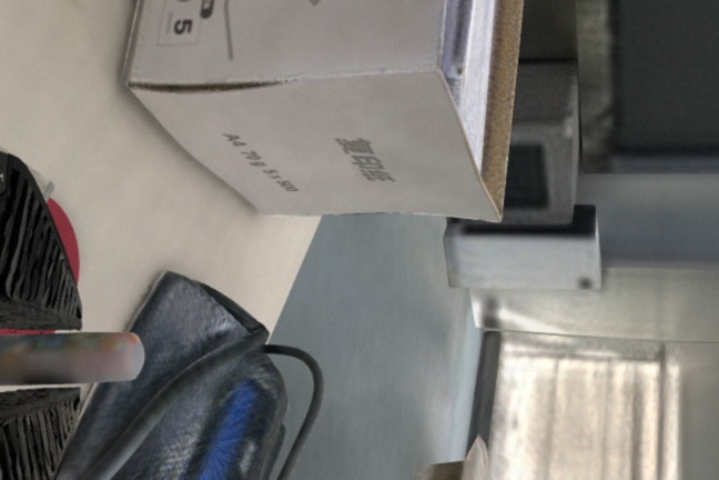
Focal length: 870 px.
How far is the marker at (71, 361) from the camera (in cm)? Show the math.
Physical size ~ 1.1 cm
Opposite edges: (71, 332), (72, 384)
Size in the image = sqrt((72 - 71)**2 + (384 - 332)**2) = 52 px
Distance from the camera = focal length * physical size / size in the image = 870 * 1.1 / 52 = 18.4 cm
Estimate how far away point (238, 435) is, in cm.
63.1
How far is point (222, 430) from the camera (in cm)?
62.1
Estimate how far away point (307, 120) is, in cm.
59.3
